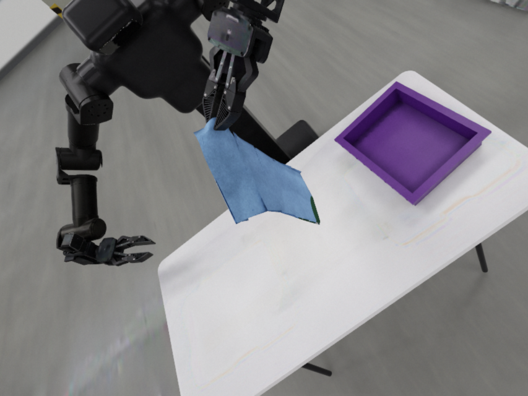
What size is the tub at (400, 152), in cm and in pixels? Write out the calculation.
True size ≈ 28.0 cm
Opposite edges: (378, 177), (439, 104)
Size in pixels = √((439 - 378)² + (177 - 104)²) = 95 px
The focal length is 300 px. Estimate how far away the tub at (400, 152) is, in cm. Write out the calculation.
Distance = focal length · true size / size in pixels = 300 · 28.0 / 95 = 88.4 cm
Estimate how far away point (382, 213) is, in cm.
87.3
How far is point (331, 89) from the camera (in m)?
2.272
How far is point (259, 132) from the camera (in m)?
1.440
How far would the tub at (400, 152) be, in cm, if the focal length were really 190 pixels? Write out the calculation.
Distance = focal length · true size / size in pixels = 190 · 28.0 / 95 = 56.0 cm
